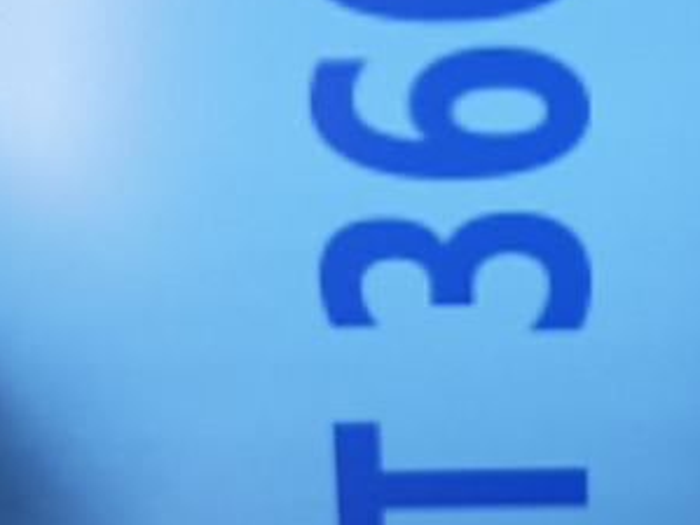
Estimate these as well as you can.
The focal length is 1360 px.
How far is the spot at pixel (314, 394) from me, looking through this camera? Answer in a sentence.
In camera coordinates, the spot at pixel (314, 394) has a depth of 65 millimeters.
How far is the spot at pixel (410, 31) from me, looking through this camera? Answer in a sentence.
In camera coordinates, the spot at pixel (410, 31) has a depth of 60 millimeters.
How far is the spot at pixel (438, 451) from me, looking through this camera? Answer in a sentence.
In camera coordinates, the spot at pixel (438, 451) has a depth of 65 millimeters.
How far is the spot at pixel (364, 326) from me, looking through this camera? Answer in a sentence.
In camera coordinates, the spot at pixel (364, 326) has a depth of 64 millimeters.
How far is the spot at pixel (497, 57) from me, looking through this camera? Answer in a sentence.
In camera coordinates, the spot at pixel (497, 57) has a depth of 60 millimeters.
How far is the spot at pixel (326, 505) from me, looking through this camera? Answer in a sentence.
In camera coordinates, the spot at pixel (326, 505) has a depth of 66 millimeters.
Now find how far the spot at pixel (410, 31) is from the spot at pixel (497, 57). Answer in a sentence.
distance from the spot at pixel (497, 57) to the spot at pixel (410, 31) is roughly 4 millimeters
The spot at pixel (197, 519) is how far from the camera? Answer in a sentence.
The photo places the spot at pixel (197, 519) at a depth of 67 millimeters.
